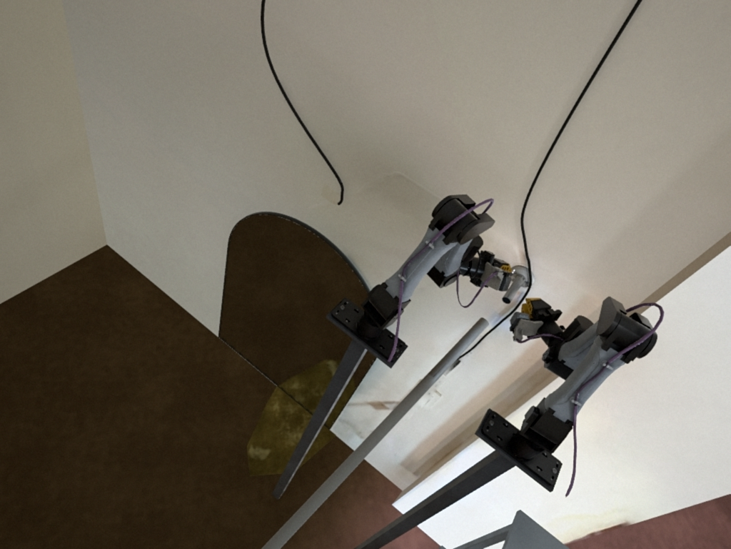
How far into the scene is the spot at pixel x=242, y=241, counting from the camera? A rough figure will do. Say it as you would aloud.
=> two hundred ten centimetres
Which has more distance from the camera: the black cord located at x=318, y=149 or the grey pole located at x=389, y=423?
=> the black cord
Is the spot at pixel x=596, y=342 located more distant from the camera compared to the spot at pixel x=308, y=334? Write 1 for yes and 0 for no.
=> 0
